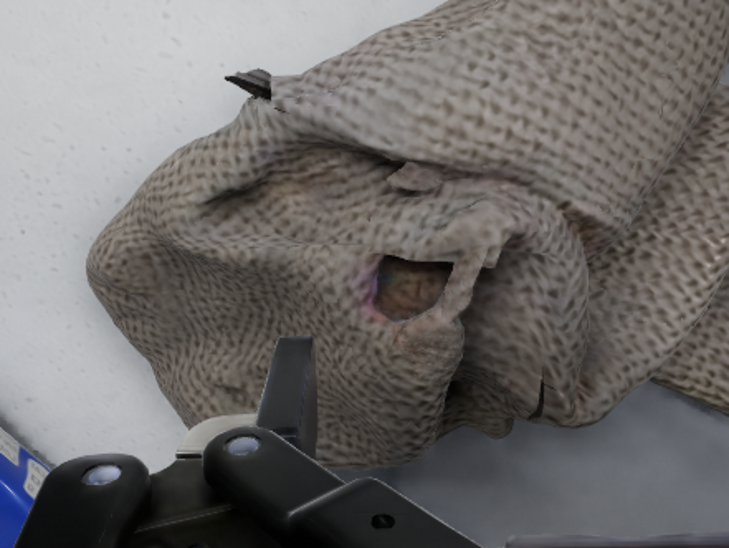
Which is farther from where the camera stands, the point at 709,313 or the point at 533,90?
the point at 709,313

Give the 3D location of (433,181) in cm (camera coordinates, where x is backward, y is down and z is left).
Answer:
(-21.3, -2.5, -1.9)

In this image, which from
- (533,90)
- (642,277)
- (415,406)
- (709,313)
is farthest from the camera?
(709,313)

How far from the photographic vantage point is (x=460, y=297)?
0.671 feet

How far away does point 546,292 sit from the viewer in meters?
0.220

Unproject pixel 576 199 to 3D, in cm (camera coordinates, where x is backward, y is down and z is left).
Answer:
(-20.9, -2.0, -5.6)

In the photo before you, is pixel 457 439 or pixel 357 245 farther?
pixel 457 439

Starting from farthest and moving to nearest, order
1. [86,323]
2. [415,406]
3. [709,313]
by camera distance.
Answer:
[86,323] > [709,313] > [415,406]

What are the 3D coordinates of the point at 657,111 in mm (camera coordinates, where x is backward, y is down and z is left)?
(-210, -43, -78)

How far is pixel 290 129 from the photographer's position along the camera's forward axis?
0.693 ft

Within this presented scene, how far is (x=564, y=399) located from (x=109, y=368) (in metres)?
0.177

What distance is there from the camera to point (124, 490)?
10.1 centimetres

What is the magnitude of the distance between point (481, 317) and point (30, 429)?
199mm

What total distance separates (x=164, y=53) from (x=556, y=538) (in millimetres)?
223

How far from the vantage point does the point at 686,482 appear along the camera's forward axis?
32.3 cm

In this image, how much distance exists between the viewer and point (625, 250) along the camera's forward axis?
252 mm

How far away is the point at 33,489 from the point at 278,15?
0.198 metres

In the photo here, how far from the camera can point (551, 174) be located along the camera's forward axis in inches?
8.12

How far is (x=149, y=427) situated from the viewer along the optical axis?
0.317 m

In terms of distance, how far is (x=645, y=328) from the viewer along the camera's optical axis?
0.250 meters

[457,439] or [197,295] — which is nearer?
[197,295]

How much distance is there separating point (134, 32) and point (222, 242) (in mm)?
89

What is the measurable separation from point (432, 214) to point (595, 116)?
0.049 metres
